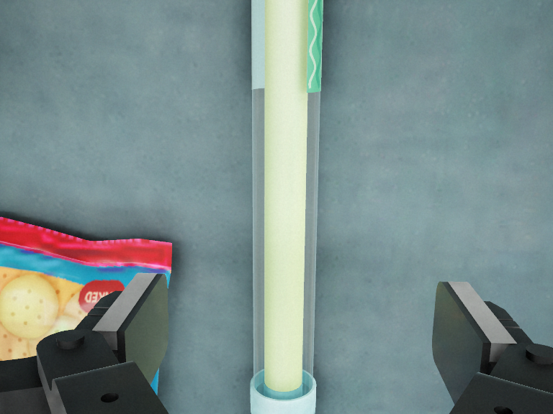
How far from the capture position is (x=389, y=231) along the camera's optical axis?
11.02 inches

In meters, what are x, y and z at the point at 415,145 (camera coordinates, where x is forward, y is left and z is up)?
(0.270, -0.064, 0.028)

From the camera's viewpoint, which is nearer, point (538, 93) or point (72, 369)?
point (72, 369)

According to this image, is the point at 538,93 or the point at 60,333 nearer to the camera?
the point at 60,333

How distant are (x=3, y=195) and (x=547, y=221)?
257mm

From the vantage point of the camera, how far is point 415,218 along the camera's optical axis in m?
0.28

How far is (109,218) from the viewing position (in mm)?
283

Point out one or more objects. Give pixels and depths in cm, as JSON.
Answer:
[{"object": "long toy", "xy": [284, 94], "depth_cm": 23.1}]

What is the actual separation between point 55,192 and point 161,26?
0.306 ft

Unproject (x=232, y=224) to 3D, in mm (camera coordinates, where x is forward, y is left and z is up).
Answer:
(282, 21, -8)

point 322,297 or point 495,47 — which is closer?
point 495,47

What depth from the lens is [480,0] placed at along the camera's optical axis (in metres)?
0.25

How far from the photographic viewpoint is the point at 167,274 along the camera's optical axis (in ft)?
0.90

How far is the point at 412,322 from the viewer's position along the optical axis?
290 millimetres

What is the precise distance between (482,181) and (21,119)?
21.4cm

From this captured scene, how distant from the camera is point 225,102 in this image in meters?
0.27

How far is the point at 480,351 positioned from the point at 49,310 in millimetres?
205

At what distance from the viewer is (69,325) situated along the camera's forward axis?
10.41 inches
